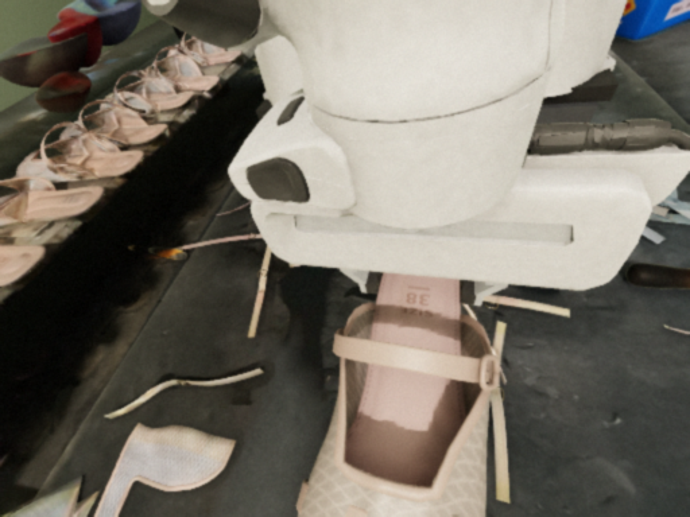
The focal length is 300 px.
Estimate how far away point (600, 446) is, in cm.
32.7
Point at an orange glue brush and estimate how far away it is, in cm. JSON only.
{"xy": [175, 255], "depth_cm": 63.9}
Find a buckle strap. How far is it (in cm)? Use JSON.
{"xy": [499, 411], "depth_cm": 36.1}
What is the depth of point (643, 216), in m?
0.12
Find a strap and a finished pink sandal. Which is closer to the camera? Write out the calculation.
Strap: pixel (131, 407), depth ≈ 45.6 cm
Finished pink sandal: pixel (121, 132), depth ≈ 57.4 cm
Depths: 45.6 < 57.4
Answer: strap
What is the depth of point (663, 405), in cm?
33.8
